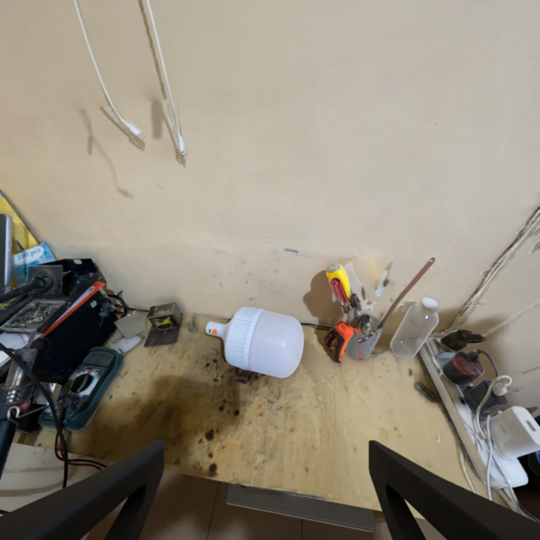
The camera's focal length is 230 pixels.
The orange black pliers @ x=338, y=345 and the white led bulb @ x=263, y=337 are one hundred sixty-eight millimetres apart.
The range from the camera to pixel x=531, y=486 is six hundred thirty-three millimetres.
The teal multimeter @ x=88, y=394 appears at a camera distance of four hundred thirty-one millimetres.
